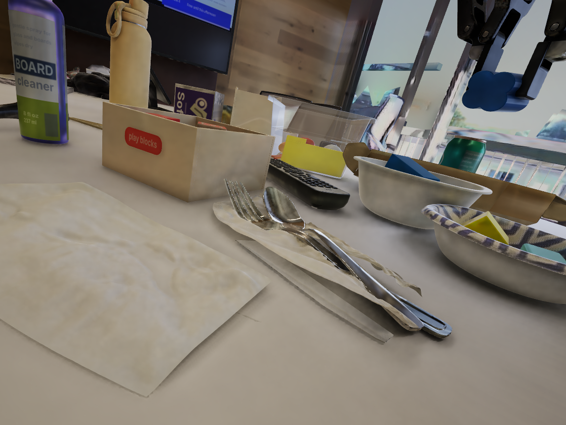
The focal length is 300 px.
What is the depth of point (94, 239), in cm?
16.6
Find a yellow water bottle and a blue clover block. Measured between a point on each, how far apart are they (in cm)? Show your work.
Yellow water bottle: at (123, 80), depth: about 69.2 cm
Blue clover block: at (504, 88), depth: about 23.5 cm
Offset across the image: about 56.7 cm
Depth offset = 69.2 - 23.5 = 45.7 cm
Distance = sqrt(offset across the image^2 + depth offset^2) = sqrt(56.7^2 + 45.7^2) = 72.8 cm
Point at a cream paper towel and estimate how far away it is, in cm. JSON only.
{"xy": [54, 262], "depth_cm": 13.0}
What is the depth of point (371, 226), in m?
0.32
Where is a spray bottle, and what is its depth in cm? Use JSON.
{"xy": [43, 97], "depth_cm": 33.1}
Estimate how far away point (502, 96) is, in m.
0.24
